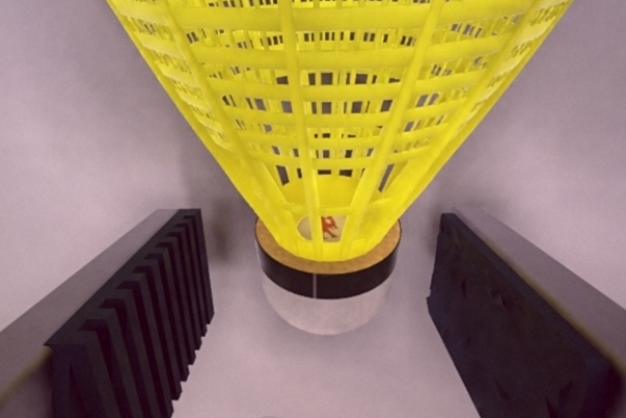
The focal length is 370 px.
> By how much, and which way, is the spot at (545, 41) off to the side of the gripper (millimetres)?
43 mm to the right
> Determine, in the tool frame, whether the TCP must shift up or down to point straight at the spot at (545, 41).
up
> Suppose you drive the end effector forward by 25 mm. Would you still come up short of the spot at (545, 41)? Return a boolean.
false
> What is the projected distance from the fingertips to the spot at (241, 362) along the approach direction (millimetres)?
13 mm
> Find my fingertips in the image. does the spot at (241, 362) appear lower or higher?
lower
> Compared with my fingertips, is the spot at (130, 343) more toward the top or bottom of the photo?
bottom
